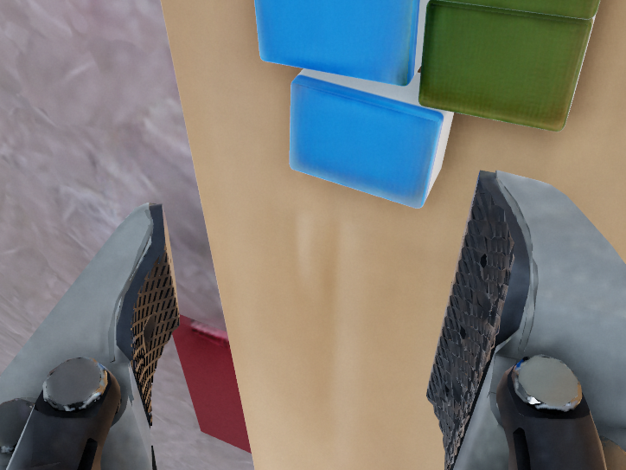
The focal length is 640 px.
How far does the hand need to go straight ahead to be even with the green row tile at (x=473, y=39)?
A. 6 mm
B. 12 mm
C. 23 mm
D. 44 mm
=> D. 44 mm
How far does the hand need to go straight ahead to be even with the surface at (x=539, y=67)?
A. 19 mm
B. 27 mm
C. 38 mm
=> C. 38 mm
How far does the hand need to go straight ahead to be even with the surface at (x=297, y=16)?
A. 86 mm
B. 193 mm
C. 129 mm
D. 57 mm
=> D. 57 mm
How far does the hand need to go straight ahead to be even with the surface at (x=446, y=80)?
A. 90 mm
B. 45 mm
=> B. 45 mm
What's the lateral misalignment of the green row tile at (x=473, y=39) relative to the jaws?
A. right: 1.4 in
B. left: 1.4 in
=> A. right: 1.4 in
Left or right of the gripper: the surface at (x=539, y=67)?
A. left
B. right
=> B. right
